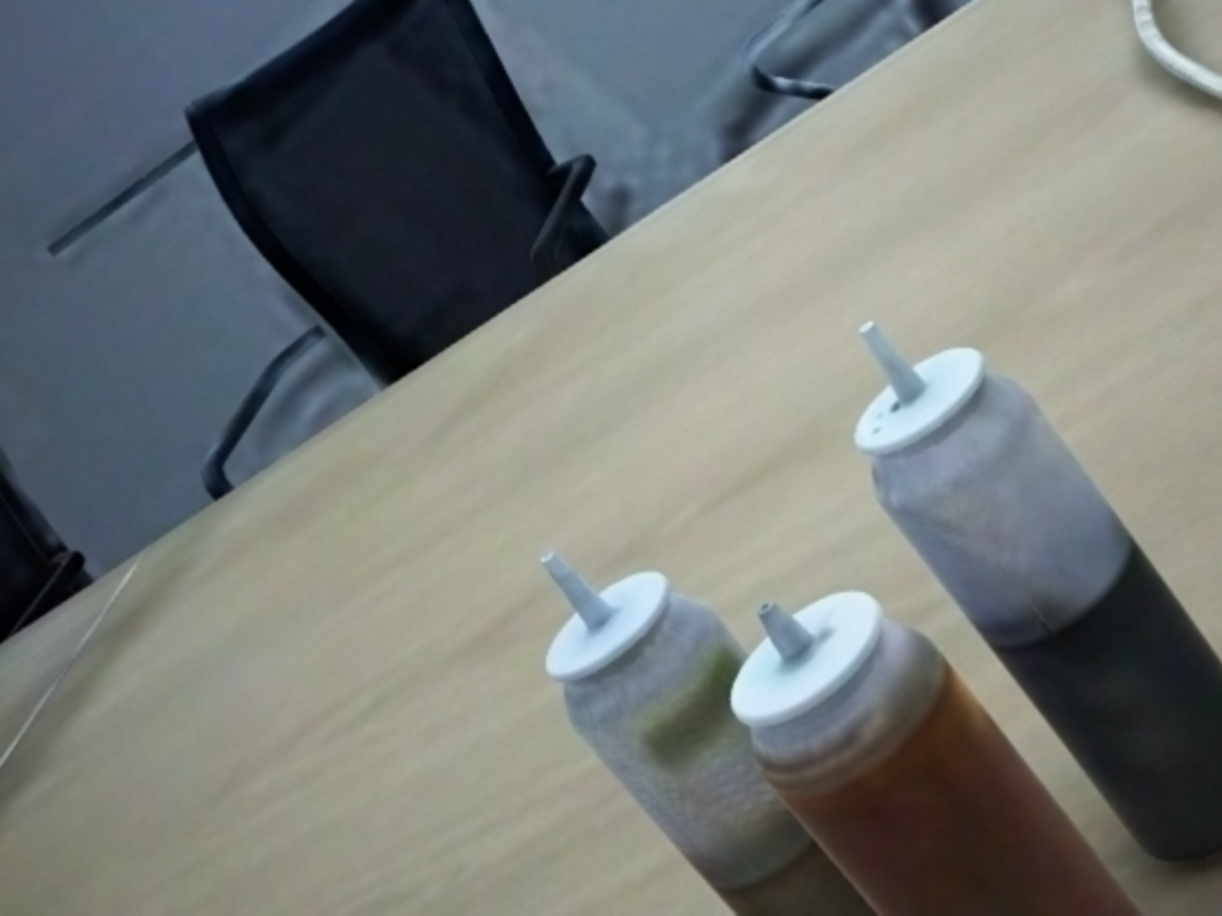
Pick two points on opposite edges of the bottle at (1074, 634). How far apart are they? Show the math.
Real size ≈ 4.8 cm
Edges: (1015, 679), (1160, 572)
Size in the image = sqrt((1160 - 1015)^2 + (679 - 572)^2) = 180 px
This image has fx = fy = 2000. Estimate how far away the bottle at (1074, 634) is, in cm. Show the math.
Distance = focal length * real size / size in the image = 2000 * 4.8 / 180 = 53.3 cm
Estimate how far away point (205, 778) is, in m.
1.133
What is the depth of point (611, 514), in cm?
106.6
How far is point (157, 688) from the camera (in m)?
1.347
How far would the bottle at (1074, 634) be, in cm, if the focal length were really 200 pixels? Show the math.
Distance = focal length * real size / size in the image = 200 * 4.8 / 180 = 5.3 cm
